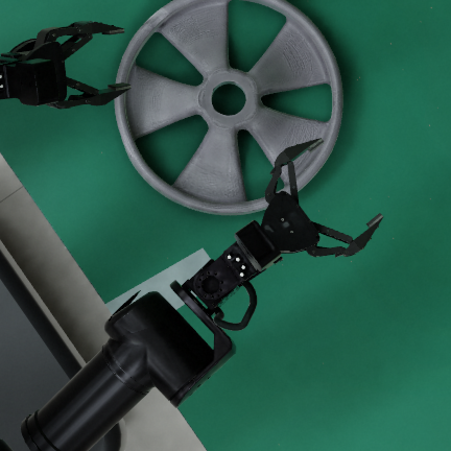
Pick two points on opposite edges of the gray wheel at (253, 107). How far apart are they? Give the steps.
Actual span ~ 29.1 cm
Endpoints: (115, 107), (343, 107)
Apparent span = 343 - 115 = 228 px
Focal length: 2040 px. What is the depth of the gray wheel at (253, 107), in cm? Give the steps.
Depth = focal length * actual span / apparent span = 2040 * 29.1 / 228 = 260.4 cm
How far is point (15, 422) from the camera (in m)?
3.197
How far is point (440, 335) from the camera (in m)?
2.602
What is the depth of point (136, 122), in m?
2.627
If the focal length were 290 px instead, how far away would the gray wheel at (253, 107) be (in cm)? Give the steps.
Depth = focal length * actual span / apparent span = 290 * 29.1 / 228 = 37.0 cm
